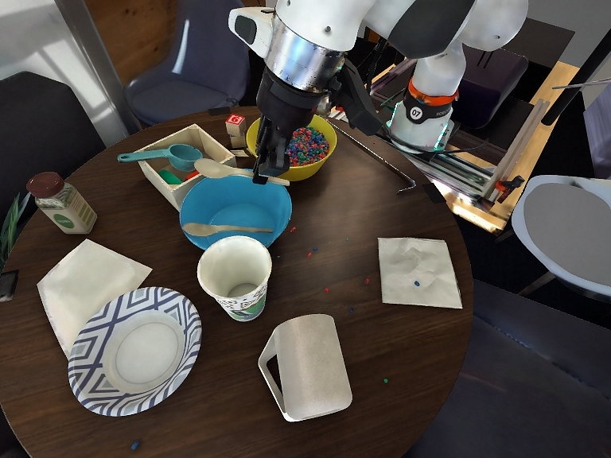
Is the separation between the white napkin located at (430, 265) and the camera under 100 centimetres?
Yes
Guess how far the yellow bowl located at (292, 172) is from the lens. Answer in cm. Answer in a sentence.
It's roughly 57 centimetres from the lens.
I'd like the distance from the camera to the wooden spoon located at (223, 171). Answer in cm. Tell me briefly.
Somewhere near 46 centimetres.
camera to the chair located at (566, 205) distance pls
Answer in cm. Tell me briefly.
Estimated at 145 centimetres.
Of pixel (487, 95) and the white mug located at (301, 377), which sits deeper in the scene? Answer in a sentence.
Pixel (487, 95) is more distant.
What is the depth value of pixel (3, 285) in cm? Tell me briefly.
Roughly 46 centimetres from the viewpoint.
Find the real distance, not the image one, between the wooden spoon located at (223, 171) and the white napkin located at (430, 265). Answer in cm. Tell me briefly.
approx 36 centimetres
